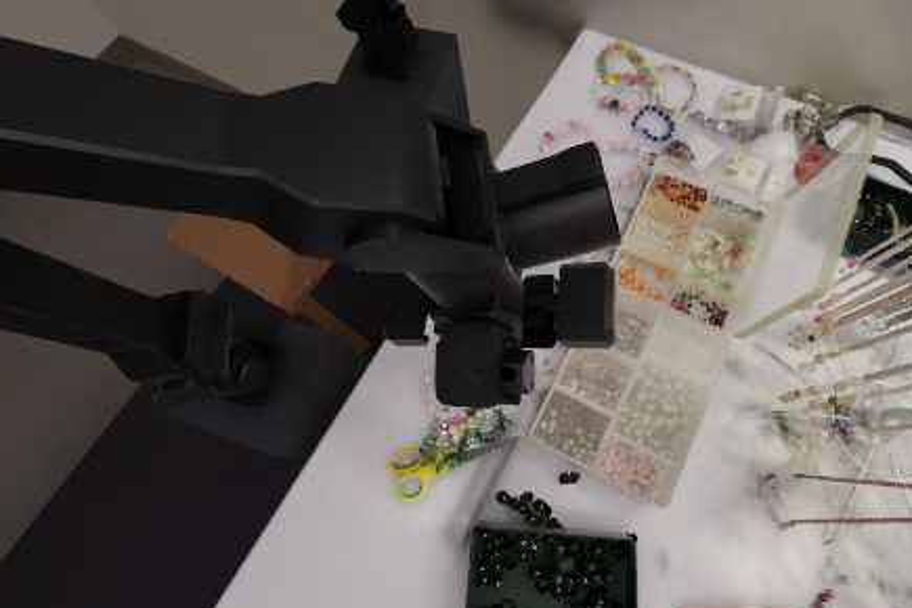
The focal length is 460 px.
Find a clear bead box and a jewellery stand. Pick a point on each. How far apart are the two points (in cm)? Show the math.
Clear bead box: pixel (594, 418), depth ≈ 42.5 cm
Jewellery stand: pixel (866, 414), depth ≈ 43.0 cm
Gap in the image plane ≈ 25.8 cm
Depth gap = 43.0 - 42.5 = 0.5 cm
Straight-line distance = sqrt(gap in the image plane^2 + depth gap^2) = sqrt(25.8^2 + 0.5^2) = 25.8 cm
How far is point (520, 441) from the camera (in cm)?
46.2
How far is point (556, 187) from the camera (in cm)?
22.0
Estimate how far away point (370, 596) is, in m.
0.426
